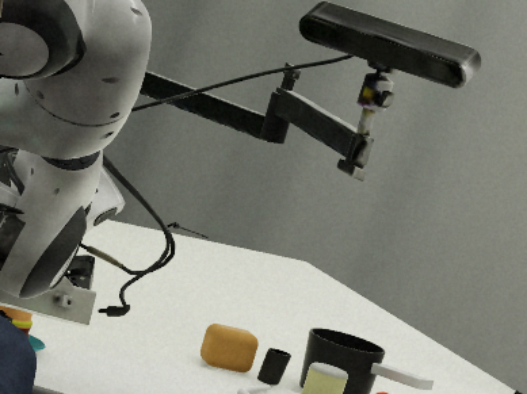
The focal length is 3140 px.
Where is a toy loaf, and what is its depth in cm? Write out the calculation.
Location: (239, 358)
Edges: (203, 342), (255, 354)
Span in the image = sqrt((255 - 203)^2 + (354 - 342)^2) = 53 px
Actual span ≈ 6.4 cm
Depth = focal length * actual span / span in the image = 3140 * 6.4 / 53 = 379.2 cm
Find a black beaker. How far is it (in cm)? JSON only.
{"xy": [278, 358], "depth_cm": 368.8}
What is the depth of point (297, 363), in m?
3.888
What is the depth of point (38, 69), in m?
2.770
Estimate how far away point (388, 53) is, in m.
2.890
